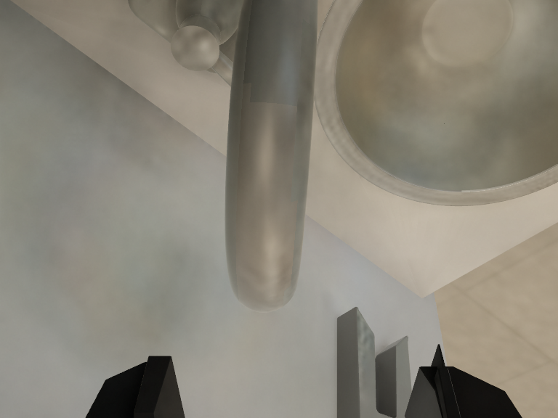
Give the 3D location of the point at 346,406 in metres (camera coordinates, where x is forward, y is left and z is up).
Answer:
(0.264, -0.030, -0.088)

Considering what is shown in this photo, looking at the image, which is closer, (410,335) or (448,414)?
(448,414)

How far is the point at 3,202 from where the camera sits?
0.680 feet

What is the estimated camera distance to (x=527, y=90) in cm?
33.1

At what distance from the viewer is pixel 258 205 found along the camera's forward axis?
12.9cm

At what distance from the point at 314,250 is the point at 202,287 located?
9.4 cm

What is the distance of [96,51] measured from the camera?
0.930 feet

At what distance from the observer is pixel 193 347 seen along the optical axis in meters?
0.23

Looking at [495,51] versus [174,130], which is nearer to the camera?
[174,130]

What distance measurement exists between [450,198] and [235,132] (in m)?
0.23

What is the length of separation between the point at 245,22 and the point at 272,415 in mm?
165

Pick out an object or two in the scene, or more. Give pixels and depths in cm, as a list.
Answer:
- spout [264, 152]: 12.6 cm

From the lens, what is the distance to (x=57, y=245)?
213 mm

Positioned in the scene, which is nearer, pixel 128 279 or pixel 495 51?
pixel 128 279

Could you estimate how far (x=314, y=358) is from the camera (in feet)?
0.91

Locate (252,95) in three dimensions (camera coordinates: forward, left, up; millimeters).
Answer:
(126, 6, 24)

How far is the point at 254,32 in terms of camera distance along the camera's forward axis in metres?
0.13

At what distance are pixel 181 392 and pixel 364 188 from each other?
162 millimetres
